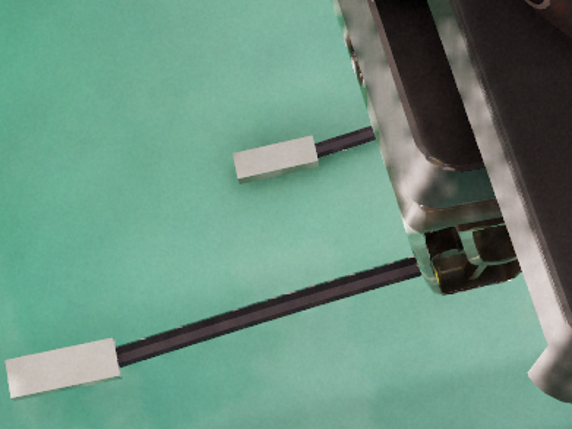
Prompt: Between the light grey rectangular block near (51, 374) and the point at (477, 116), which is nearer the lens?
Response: The point at (477, 116), it seems.

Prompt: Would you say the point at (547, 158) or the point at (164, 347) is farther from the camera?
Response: That would be the point at (164, 347).

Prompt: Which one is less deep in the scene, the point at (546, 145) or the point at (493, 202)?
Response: The point at (546, 145).

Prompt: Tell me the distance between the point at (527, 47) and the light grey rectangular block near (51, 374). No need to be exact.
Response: The distance is about 0.12 meters.

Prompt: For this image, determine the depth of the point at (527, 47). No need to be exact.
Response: The depth is 0.18 meters.

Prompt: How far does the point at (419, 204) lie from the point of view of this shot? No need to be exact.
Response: Maybe 0.20 meters.

